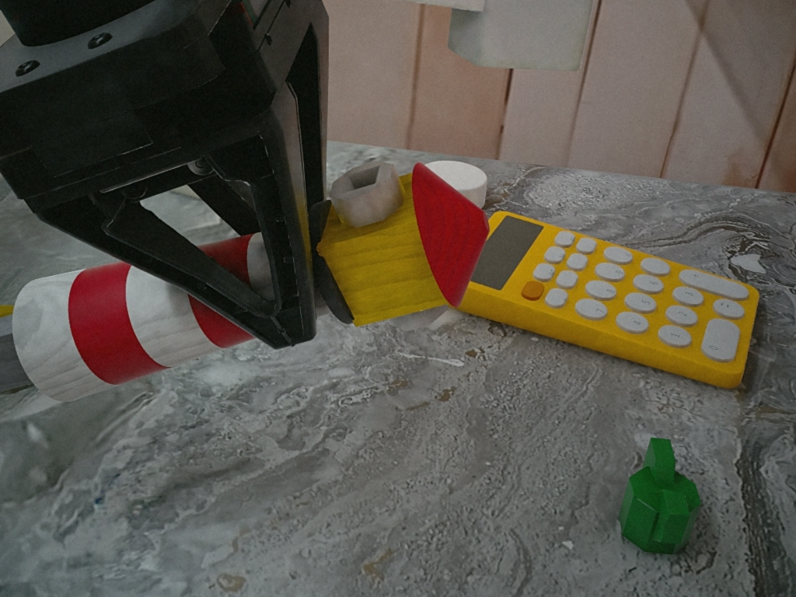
[INFO] estimated width of the small green toy: 0.025 m.
[INFO] farther from lens, the small green toy or the lighthouse at (413, 235): The small green toy.
[INFO] estimated 3D distance, the lighthouse at (413, 235) to the yellow calculator at (675, 307): 0.231 m.
